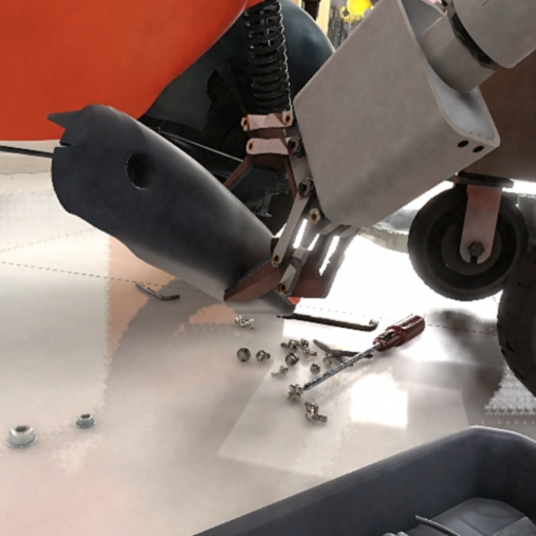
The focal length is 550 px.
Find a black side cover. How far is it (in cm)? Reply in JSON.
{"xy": [185, 215], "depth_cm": 28.8}
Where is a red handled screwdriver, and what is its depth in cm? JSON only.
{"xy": [396, 334], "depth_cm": 60.9}
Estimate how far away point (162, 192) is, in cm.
27.2
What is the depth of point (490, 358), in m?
0.61
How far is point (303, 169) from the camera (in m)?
0.31
